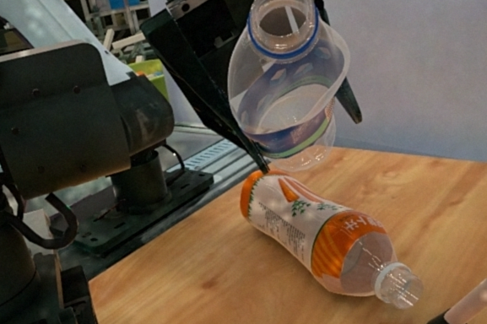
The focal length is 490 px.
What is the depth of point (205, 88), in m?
0.326
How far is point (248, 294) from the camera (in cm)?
42.8
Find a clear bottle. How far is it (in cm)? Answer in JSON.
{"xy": [284, 45], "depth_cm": 20.2}
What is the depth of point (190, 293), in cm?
44.5
